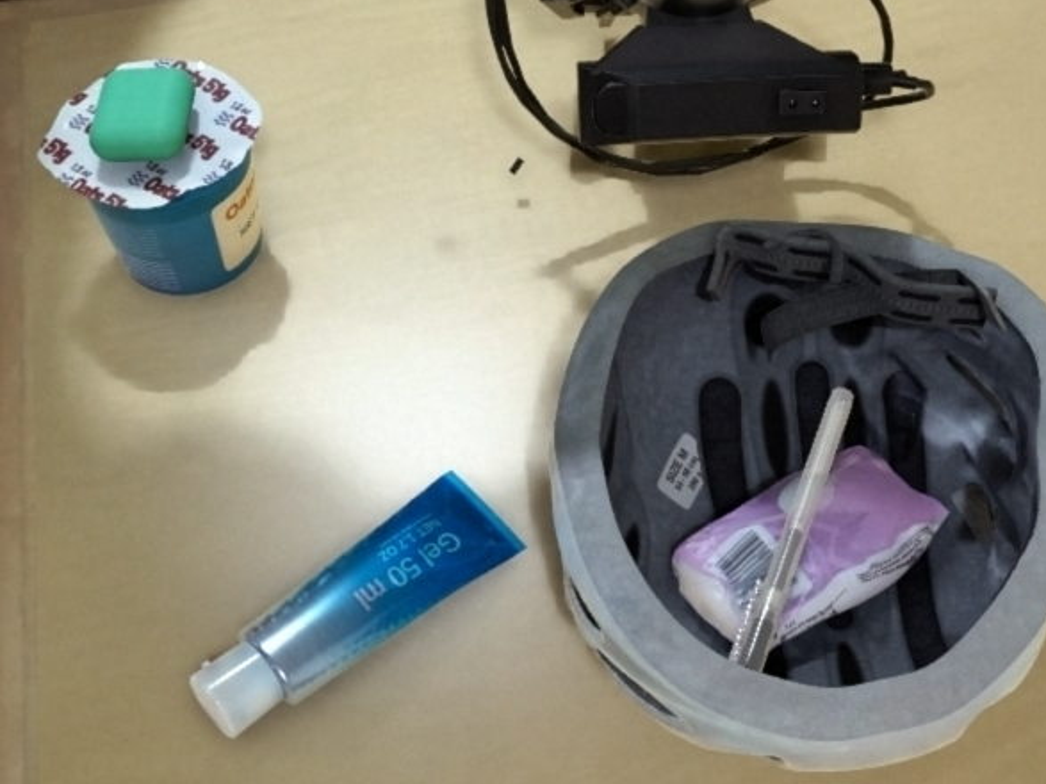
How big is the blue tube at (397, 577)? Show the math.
Actual size ≈ 12.3 cm
Edges: (274, 673), (489, 507)
Apparent size = √((489 - 274)² + (673 - 507)²) = 272 px
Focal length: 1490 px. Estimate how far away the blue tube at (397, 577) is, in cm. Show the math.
Distance = focal length × actual size / apparent size = 1490 × 12.3 / 272 = 67.4 cm
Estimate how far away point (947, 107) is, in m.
0.870
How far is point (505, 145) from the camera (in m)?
0.834
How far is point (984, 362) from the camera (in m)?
0.661
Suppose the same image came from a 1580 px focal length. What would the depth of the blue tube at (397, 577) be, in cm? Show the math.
Distance = focal length × actual size / apparent size = 1580 × 12.3 / 272 = 71.4 cm
